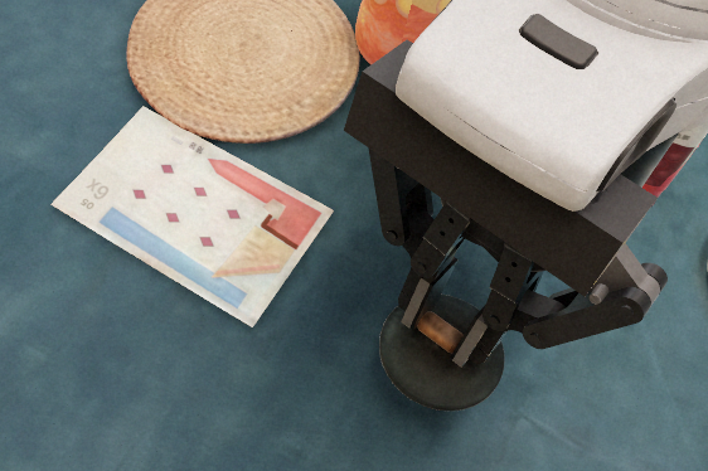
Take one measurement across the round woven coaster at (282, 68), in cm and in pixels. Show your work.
Real size ≈ 15.4 cm
Edges: (127, 54), (358, 54)
Apparent size = 358 - 127 = 231 px
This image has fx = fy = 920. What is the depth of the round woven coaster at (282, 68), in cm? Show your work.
Distance = focal length * real size / apparent size = 920 * 15.4 / 231 = 61.3 cm
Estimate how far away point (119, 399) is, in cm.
48.3
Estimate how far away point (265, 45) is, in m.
0.620
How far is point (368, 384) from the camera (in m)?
0.499
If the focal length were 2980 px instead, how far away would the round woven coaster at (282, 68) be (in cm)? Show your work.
Distance = focal length * real size / apparent size = 2980 * 15.4 / 231 = 198.7 cm
